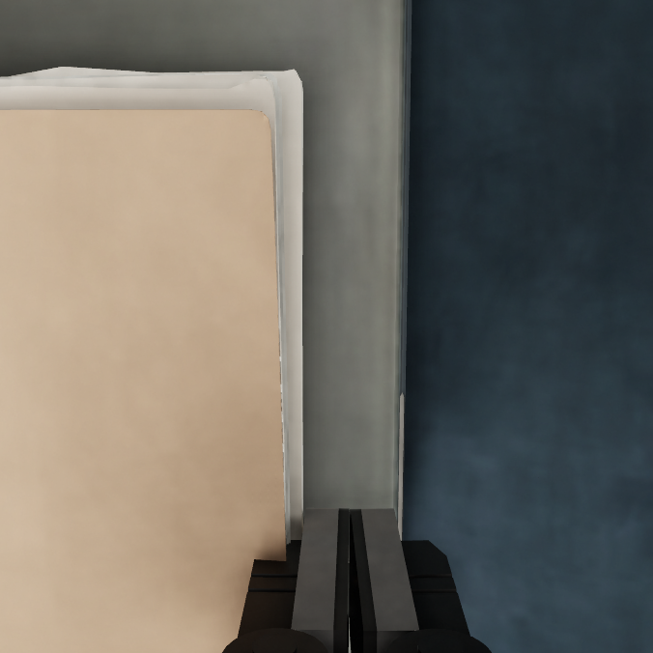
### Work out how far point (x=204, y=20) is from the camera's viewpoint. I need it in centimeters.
15.6 cm

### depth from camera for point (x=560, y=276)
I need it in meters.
0.171 m

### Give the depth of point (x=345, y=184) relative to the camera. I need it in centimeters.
15.8 cm

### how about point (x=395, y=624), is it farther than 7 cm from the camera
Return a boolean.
True

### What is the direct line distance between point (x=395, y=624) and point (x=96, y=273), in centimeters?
6.1 cm

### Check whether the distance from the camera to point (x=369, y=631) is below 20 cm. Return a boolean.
True

